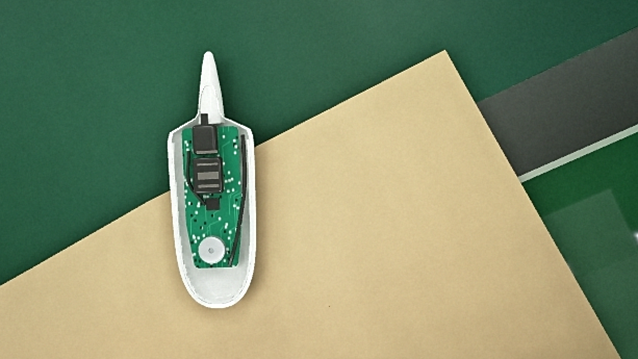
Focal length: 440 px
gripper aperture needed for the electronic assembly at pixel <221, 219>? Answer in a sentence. The real width of the electronic assembly at pixel <221, 219> is roughly 3.8 cm.
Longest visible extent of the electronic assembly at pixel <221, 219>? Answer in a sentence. At full length, the electronic assembly at pixel <221, 219> measures close to 11.4 cm.
